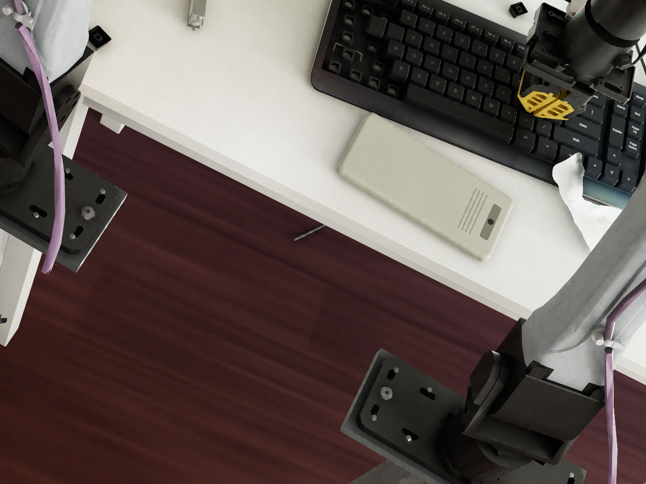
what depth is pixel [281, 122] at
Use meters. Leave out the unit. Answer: 1.058
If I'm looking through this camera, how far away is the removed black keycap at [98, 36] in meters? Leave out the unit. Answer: 1.024
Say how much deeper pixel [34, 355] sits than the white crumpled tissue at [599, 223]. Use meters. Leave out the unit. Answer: 0.550
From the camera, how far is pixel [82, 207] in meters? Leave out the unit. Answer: 0.942
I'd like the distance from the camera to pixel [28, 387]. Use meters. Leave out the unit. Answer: 1.631
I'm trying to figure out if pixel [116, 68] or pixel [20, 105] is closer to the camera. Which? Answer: pixel [20, 105]
